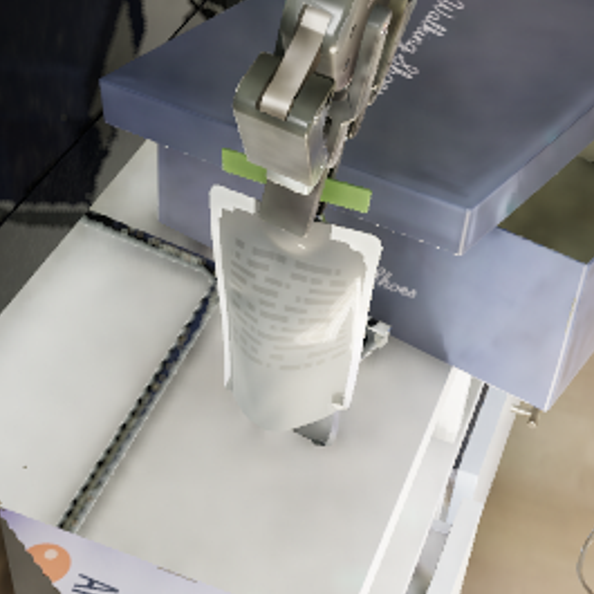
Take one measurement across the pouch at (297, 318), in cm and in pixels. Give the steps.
Real span ≈ 6.5 cm
Endpoints: (220, 303), (362, 332)
Apparent span = √((362 - 220)² + (332 - 303)²) = 145 px
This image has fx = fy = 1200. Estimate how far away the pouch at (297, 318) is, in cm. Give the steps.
Distance from the camera = focal length · real span / apparent span = 1200 · 6.5 / 145 = 53.8 cm
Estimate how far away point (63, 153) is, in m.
0.758
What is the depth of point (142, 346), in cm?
76.0
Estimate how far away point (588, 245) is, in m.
0.850
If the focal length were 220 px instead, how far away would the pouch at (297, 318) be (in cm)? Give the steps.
Distance from the camera = focal length · real span / apparent span = 220 · 6.5 / 145 = 9.9 cm
